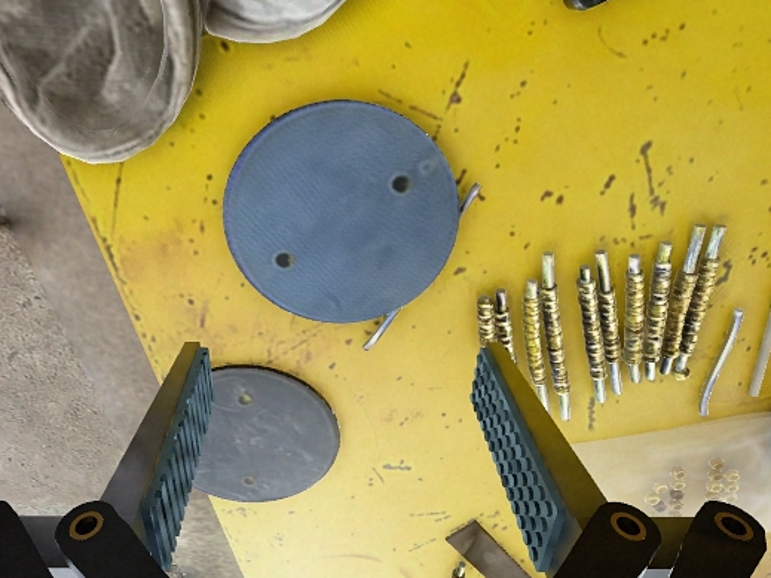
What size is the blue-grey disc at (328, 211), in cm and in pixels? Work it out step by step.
True size ~ 8.7 cm
Opposite edges: (222, 211), (460, 211)
Size in the image = 460 - 222 = 238 px
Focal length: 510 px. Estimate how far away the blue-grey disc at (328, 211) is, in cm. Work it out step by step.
Depth = focal length * true size / size in the image = 510 * 8.7 / 238 = 18.6 cm
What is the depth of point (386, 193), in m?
0.184
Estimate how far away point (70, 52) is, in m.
0.162
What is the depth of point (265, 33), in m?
0.153
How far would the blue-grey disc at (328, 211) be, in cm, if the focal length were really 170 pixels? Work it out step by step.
Depth = focal length * true size / size in the image = 170 * 8.7 / 238 = 6.2 cm
